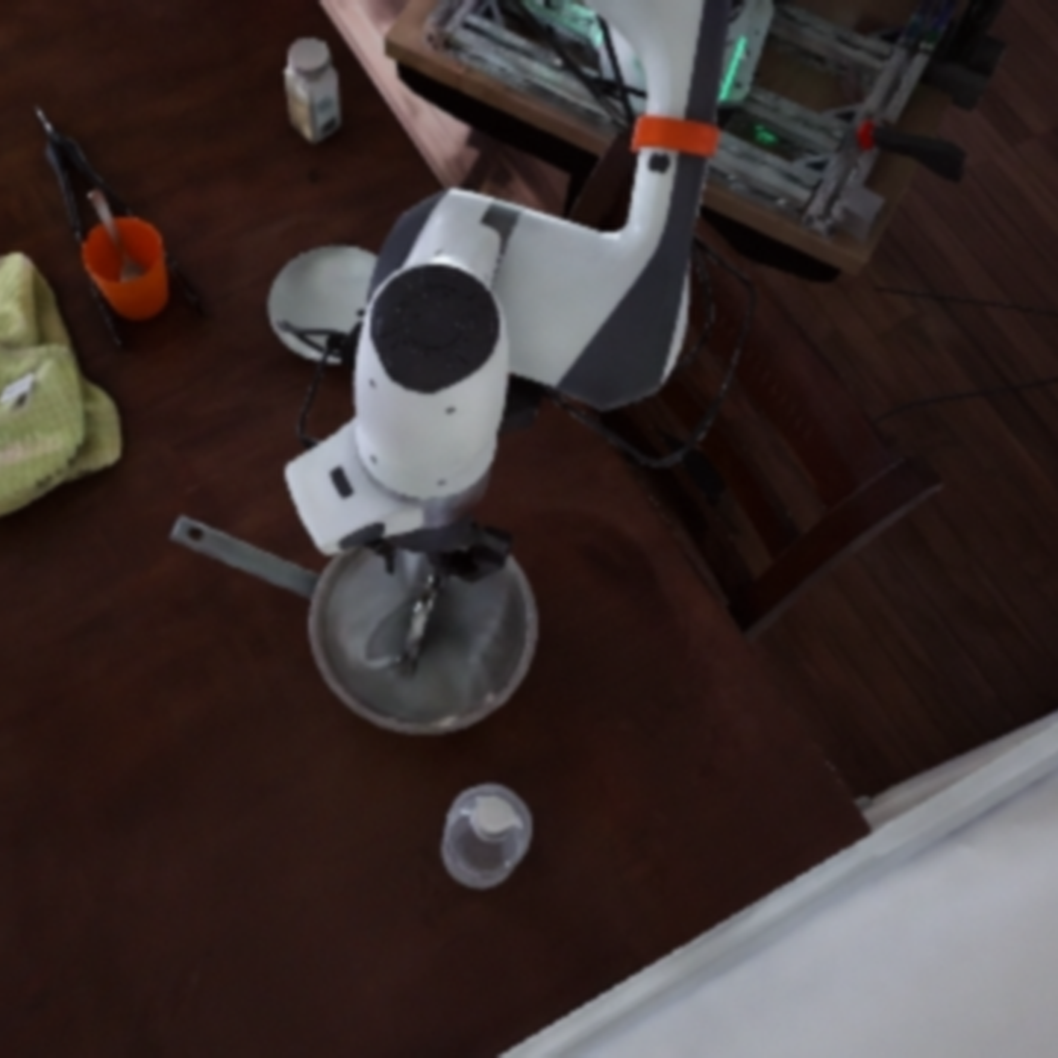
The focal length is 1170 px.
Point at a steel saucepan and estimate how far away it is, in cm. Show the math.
Location: (216, 542)
Endpoints: (174, 526), (316, 587)
Span in the image = sqrt((316 - 174)^2 + (587 - 526)^2) = 155 px
Physical span ≈ 13.2 cm
Depth = focal length * physical span / span in the image = 1170 * 13.2 / 155 = 99.6 cm
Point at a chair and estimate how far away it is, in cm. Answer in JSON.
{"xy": [815, 424], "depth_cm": 100.8}
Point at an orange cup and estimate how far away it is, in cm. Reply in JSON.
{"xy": [104, 260], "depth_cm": 117.5}
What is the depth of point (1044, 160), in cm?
227.7
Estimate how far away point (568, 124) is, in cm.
129.9
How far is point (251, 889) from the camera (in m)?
0.993
